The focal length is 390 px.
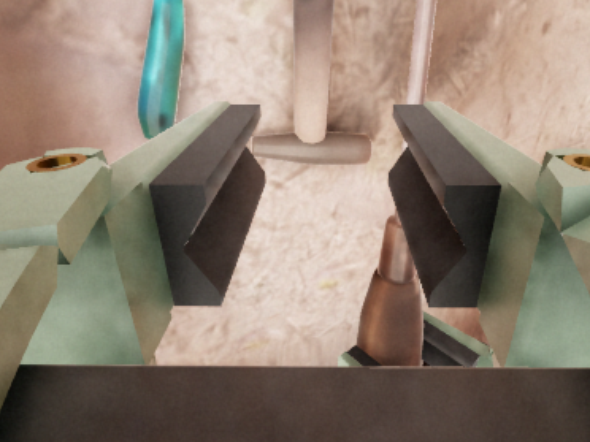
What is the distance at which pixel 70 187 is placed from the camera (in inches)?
1.60

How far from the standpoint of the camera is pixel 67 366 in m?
0.027

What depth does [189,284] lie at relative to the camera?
0.063 metres

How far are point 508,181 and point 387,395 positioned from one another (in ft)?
0.127

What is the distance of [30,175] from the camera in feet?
0.144

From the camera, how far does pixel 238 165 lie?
0.304 feet

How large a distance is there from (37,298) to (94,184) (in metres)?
0.016

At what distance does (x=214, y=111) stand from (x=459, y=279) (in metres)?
0.062

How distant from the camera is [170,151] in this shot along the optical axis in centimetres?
6.5

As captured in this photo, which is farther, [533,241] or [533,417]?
[533,241]

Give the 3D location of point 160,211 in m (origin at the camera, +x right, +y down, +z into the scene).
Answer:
(-0.018, -0.002, 0.057)

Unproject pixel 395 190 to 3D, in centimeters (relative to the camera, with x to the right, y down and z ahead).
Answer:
(2.5, -0.8, 9.3)

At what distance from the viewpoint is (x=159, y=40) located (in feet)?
0.792

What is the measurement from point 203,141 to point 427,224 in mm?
43

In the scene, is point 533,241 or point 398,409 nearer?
point 398,409

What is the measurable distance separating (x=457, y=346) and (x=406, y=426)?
0.216 m

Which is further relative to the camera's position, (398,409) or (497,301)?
(497,301)

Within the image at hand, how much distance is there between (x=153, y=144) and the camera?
2.67 inches

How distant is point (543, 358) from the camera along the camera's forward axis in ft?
0.161

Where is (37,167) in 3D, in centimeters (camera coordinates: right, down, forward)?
(-2.8, -0.6, 4.6)
